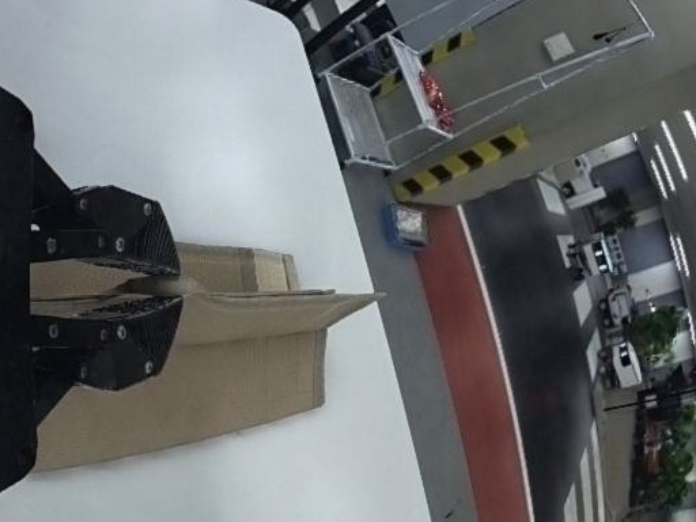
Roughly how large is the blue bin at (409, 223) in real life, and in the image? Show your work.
Actual size ~ 23.2 cm
Edge pixels: (404, 206), (410, 249)
Size in pixels = sqrt((410 - 404)**2 + (249 - 206)**2) = 43 px
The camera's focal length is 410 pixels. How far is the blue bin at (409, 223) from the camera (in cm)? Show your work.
Distance = focal length * actual size / size in pixels = 410 * 23.2 / 43 = 221.2 cm
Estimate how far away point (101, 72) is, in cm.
31.8
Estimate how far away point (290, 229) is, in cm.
44.1
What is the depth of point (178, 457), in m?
0.282
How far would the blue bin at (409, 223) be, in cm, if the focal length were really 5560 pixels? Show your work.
Distance = focal length * actual size / size in pixels = 5560 * 23.2 / 43 = 2999.8 cm
